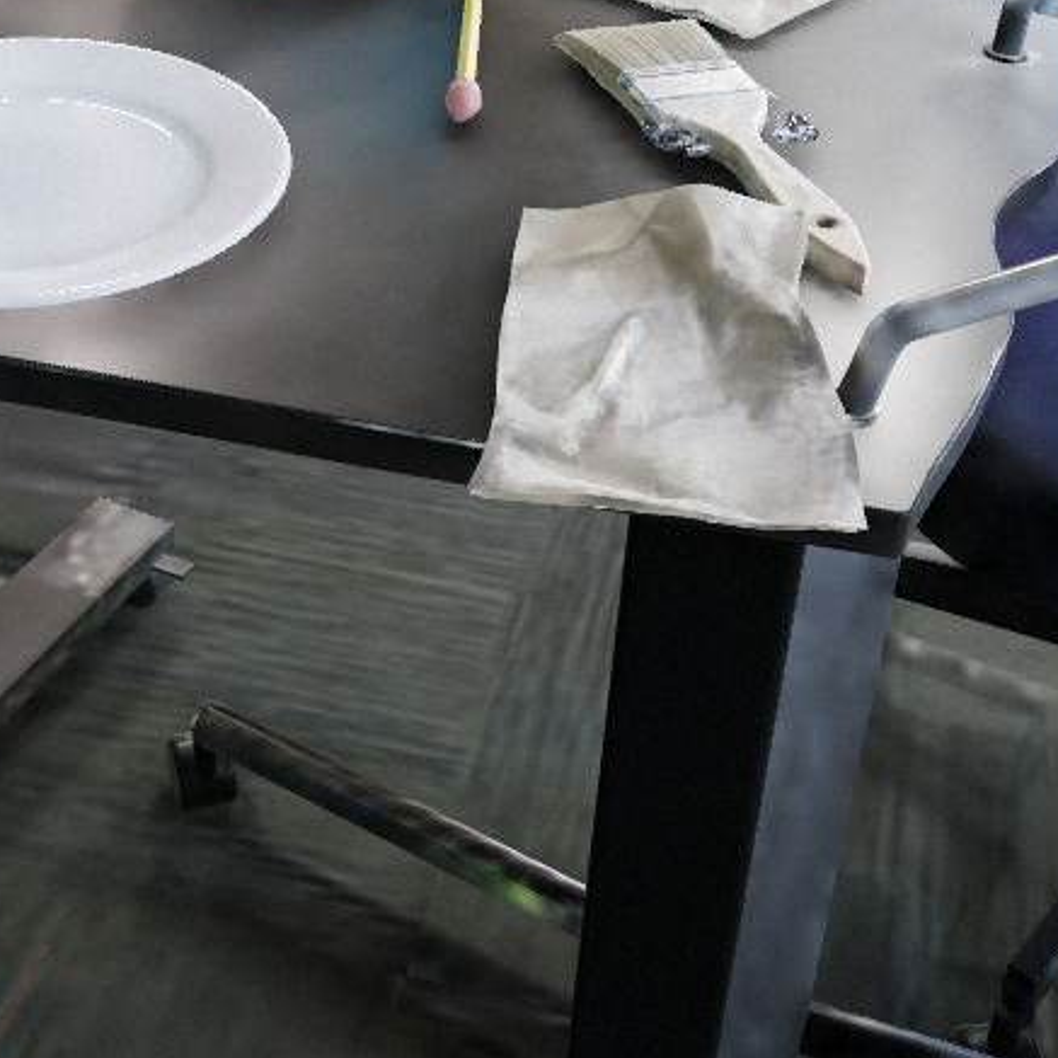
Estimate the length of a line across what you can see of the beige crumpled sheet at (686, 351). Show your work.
Physical size: about 10.1 cm
Edges: (501, 330), (827, 367)
Size in the image = sqrt((827 - 501)^2 + (367 - 330)^2) = 328 px
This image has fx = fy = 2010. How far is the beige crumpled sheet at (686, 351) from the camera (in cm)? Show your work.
Depth = focal length * physical size / size in the image = 2010 * 10.1 / 328 = 61.9 cm
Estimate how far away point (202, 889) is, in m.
1.320
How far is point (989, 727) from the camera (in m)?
1.497
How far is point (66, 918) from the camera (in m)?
1.293
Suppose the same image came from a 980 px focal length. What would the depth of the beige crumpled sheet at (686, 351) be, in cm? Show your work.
Depth = focal length * physical size / size in the image = 980 * 10.1 / 328 = 30.2 cm
